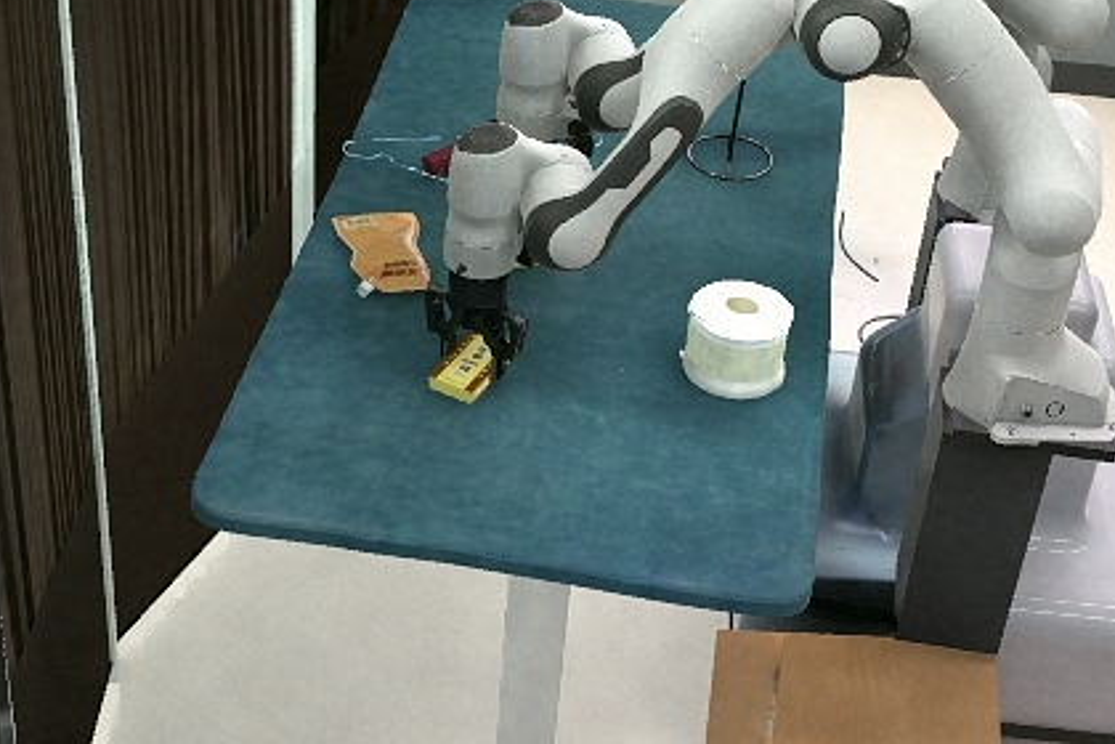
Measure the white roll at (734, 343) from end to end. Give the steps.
Real span ≈ 15.3 cm
Edge pixels: (726, 397), (745, 281)
Apparent span = √((745 − 726)² + (397 − 281)²) = 118 px
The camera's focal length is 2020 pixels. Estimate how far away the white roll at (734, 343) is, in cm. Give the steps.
Depth = focal length × real span ÷ apparent span = 2020 × 15.3 ÷ 118 = 261.9 cm
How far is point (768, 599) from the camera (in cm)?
227.2
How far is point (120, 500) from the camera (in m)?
2.99
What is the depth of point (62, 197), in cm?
251.2
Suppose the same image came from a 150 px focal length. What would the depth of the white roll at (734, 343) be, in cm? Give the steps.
Depth = focal length × real span ÷ apparent span = 150 × 15.3 ÷ 118 = 19.4 cm
